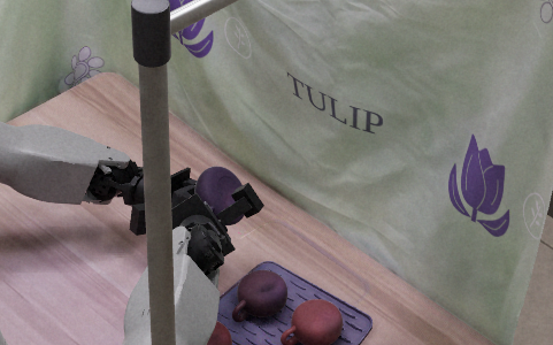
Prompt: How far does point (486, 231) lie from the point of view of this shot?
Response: Depth: 2.35 meters.

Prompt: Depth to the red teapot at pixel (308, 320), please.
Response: The red teapot at pixel (308, 320) sits about 2.39 meters away.

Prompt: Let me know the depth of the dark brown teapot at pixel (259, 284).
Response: Approximately 2.45 meters.

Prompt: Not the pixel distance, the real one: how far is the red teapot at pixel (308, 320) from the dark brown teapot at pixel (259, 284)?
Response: I'd say 0.11 meters.

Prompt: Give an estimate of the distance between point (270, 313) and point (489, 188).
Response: Around 0.41 meters.

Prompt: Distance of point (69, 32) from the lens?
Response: Maybe 2.88 meters.

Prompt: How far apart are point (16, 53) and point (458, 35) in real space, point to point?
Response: It comes to 0.91 meters.

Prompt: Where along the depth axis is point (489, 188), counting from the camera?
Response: Somewhere near 2.31 meters.

